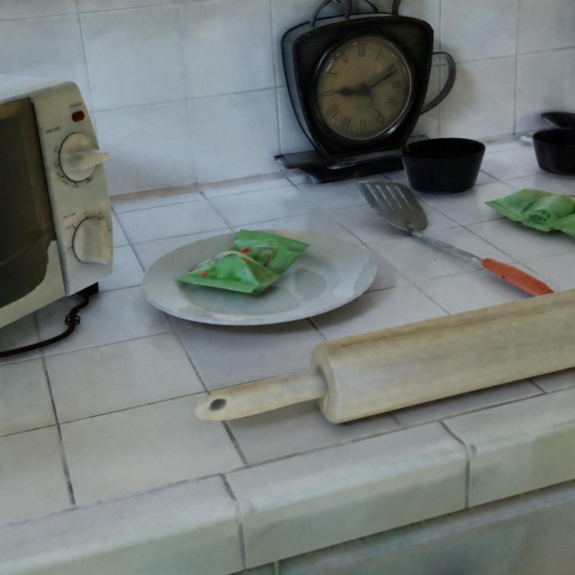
The black pot at (434, 160) appears at a camera distance of 41 inches.
In the comparison between the black clock at (345, 113) and the green bag at (261, 260), the closer to the camera is the green bag.
From the surface at (322, 523) to the surface at (193, 190) it is 25 inches.
